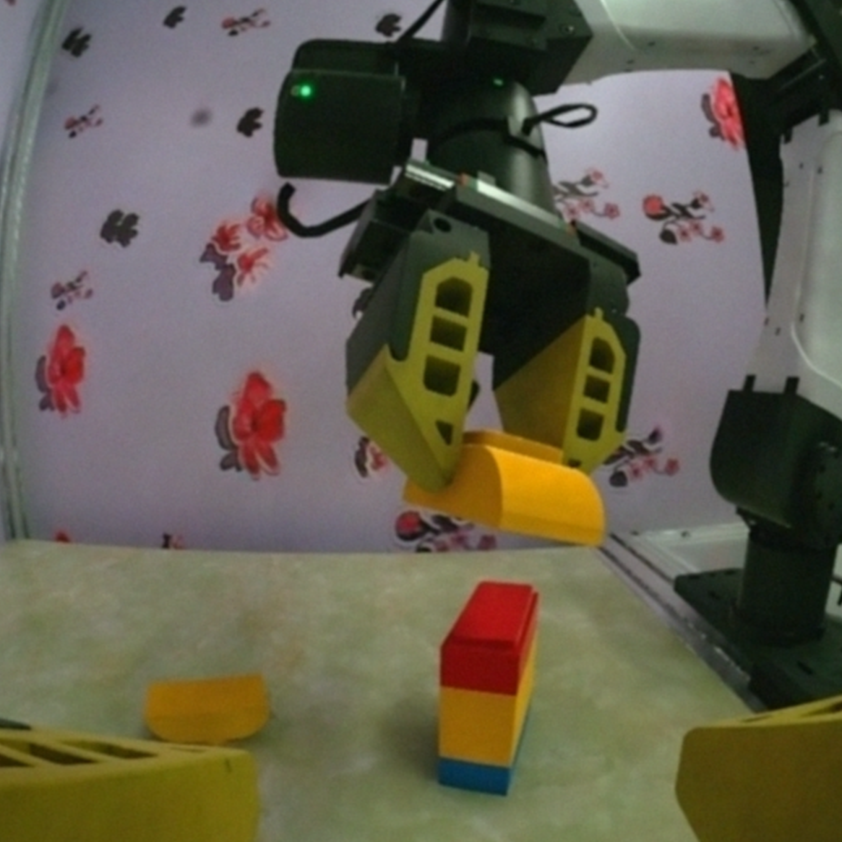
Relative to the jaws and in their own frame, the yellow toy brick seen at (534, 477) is nineteen millimetres to the right, fifty-two millimetres up and forty-nine millimetres forward.
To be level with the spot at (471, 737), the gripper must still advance one hundred thirty-one millimetres.
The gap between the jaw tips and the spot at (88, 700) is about two hundred eighty-eight millimetres.
